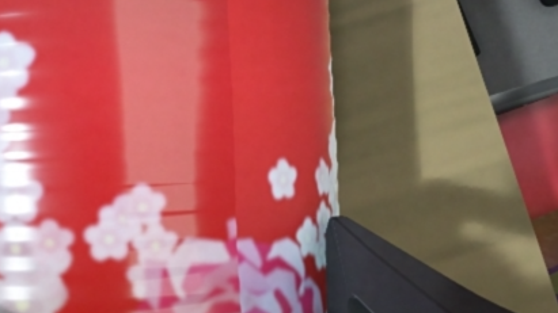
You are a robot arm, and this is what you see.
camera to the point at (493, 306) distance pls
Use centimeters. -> The depth is 9 centimetres.
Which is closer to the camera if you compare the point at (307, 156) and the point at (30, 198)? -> I'd say the point at (30, 198).
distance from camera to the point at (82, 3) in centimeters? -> Roughly 9 centimetres.
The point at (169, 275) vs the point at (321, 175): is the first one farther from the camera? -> No
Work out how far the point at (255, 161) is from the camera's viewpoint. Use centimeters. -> I'd say 11 centimetres.
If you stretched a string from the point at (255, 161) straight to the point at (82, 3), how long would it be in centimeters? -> It comes to 4 centimetres.
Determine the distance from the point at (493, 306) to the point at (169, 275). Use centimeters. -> I'd say 4 centimetres.
